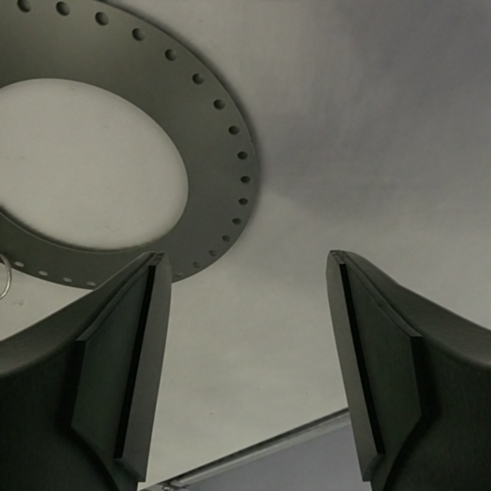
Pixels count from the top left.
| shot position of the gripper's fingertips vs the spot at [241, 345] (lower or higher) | higher |
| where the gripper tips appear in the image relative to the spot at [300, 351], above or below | above |
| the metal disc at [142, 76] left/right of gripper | left |
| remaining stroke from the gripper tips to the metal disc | 5.4 cm |
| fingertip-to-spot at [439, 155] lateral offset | 7.5 cm right |
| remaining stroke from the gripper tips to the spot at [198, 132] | 5.1 cm |
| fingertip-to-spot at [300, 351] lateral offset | 3.3 cm right |
